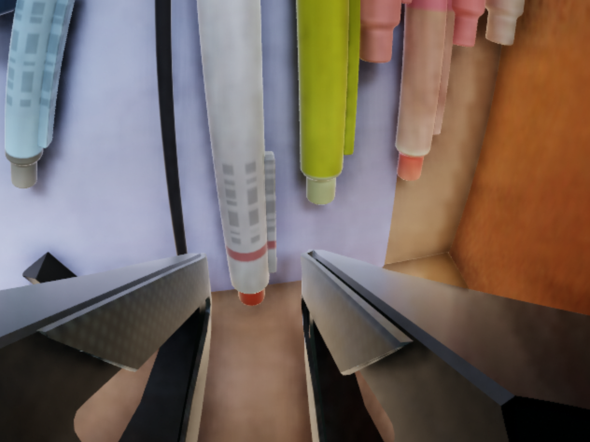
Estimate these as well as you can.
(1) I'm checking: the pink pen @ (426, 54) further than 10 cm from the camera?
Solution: no
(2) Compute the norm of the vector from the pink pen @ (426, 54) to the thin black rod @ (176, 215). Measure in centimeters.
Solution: roughly 6.7 cm
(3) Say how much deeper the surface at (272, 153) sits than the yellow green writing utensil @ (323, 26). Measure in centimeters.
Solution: roughly 2.0 cm
